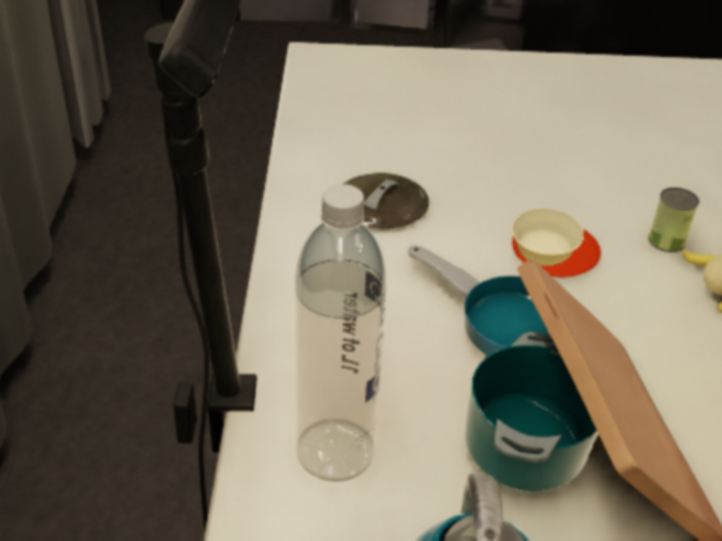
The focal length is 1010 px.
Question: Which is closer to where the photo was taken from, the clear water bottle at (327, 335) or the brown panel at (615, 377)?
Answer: The clear water bottle.

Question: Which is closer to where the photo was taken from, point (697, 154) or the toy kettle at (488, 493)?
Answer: The toy kettle at (488, 493).

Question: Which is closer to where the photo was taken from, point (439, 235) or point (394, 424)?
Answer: Point (394, 424).

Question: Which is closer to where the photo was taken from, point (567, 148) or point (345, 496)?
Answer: Point (345, 496).

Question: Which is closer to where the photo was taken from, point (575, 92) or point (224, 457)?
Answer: Point (224, 457).

